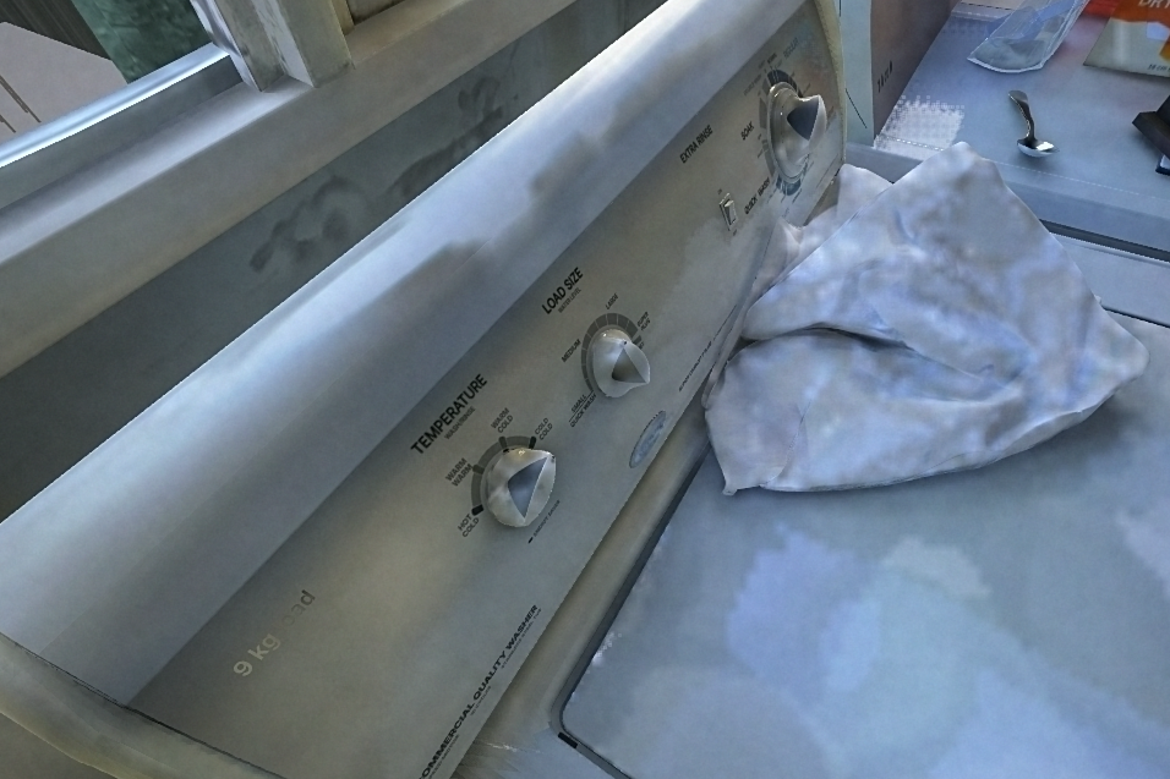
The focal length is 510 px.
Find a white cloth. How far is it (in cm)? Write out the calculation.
Position in the image: (863, 302)
Endpoints: (887, 181), (943, 473)
Size in pixels = sqrt((943 - 887)^2 + (473 - 181)^2) = 297 px
Actual size: about 21.7 cm
Depth = focal length * actual size / size in pixels = 510 * 21.7 / 297 = 37.3 cm
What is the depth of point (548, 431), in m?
0.272
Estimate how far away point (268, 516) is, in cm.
19.2
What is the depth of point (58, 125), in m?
0.304
